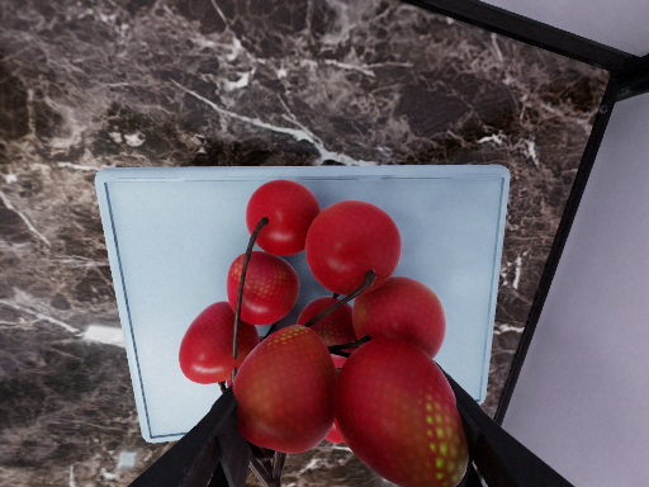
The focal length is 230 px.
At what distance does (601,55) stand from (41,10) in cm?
54.2

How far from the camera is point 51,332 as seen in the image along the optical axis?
22.6 cm

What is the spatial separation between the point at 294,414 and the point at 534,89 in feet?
1.14

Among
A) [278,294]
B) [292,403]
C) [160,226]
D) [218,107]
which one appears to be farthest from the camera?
[218,107]

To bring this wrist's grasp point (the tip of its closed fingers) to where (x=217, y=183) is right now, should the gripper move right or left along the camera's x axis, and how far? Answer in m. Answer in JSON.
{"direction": "left", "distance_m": 0.070}

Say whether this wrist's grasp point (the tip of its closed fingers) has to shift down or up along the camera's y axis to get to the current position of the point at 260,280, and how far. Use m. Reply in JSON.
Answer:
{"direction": "up", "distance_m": 0.034}

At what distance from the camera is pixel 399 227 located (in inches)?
6.17

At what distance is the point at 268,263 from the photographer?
112 mm

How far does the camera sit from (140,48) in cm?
19.4

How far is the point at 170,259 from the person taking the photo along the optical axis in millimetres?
145

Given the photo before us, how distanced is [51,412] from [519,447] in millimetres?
399

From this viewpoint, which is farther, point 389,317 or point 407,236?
point 407,236

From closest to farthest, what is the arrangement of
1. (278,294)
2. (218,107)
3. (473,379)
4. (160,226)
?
(278,294), (160,226), (473,379), (218,107)

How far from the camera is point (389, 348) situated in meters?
0.07

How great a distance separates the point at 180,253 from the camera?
0.14 meters

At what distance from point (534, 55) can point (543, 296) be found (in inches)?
11.60

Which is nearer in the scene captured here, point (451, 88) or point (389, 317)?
point (389, 317)

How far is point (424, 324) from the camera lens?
0.08 m

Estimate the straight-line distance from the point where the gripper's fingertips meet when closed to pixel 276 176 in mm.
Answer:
110

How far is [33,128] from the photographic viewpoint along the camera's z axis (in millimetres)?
196

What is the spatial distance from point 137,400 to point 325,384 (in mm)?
168

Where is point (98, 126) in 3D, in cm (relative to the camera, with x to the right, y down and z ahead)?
(-19.7, -10.2, 20.0)

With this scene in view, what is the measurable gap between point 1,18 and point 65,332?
10.62 inches

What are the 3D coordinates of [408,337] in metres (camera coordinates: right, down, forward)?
(0.029, 0.032, 0.079)

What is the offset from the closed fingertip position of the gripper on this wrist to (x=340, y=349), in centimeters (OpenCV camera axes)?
(0.2, -0.9, 0.0)

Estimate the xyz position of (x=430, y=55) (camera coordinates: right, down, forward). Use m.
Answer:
(0.101, -0.179, 0.219)

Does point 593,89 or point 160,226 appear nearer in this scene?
point 160,226
